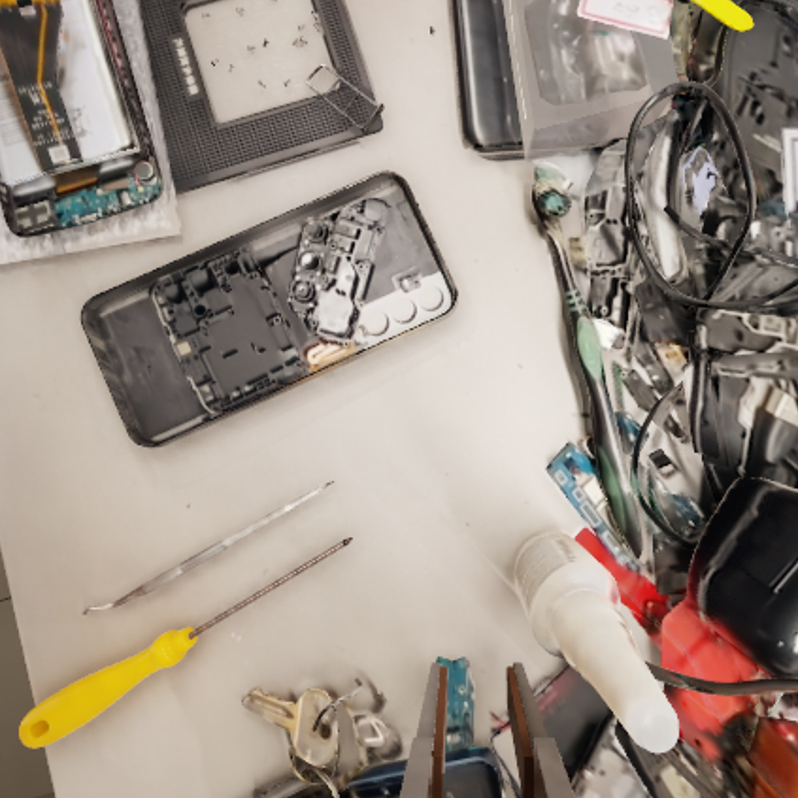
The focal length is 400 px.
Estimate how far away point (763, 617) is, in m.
0.160
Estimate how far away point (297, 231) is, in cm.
20.3
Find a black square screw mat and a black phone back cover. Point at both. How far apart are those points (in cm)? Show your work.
Black square screw mat: pixel (314, 119), depth ≈ 20.5 cm
Black phone back cover: pixel (406, 270), depth ≈ 20.3 cm
Difference in the image plane ≈ 9.1 cm
Depth difference = 20.5 - 20.3 = 0.2 cm
Distance = √(difference in the image plane² + depth difference²) = √(9.1² + 0.2²) = 9.1 cm
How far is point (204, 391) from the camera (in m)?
0.195
